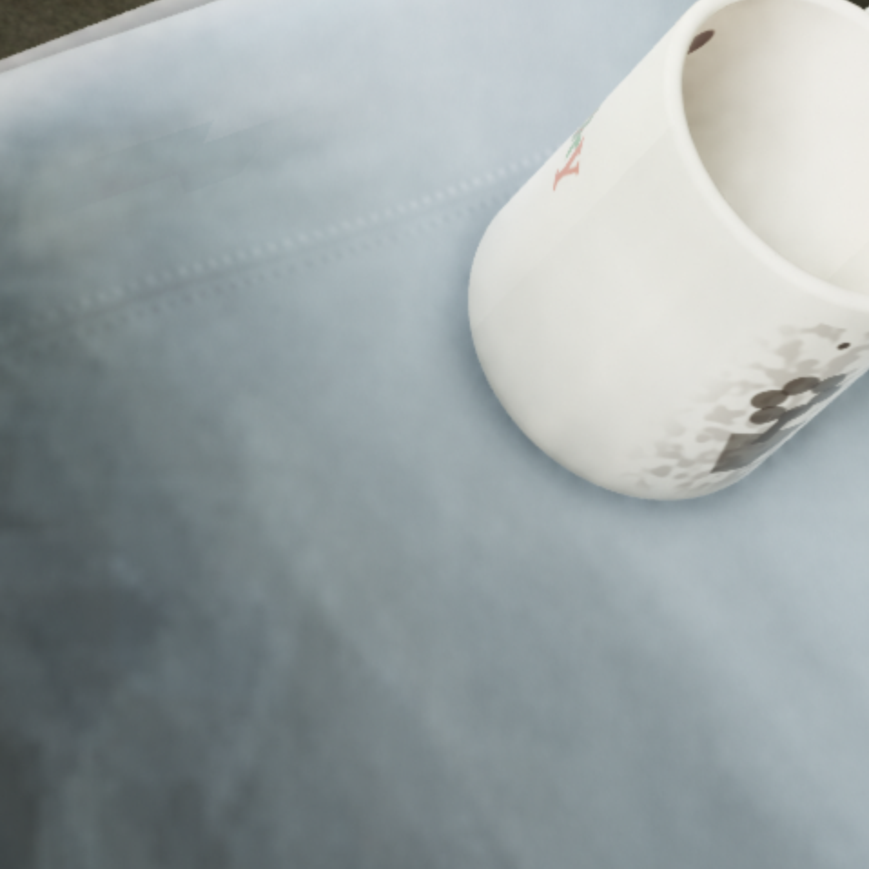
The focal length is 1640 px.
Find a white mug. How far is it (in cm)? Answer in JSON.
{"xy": [744, 247], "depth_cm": 34.3}
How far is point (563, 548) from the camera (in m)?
0.408
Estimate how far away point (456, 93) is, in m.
0.442
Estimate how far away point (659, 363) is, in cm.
37.7
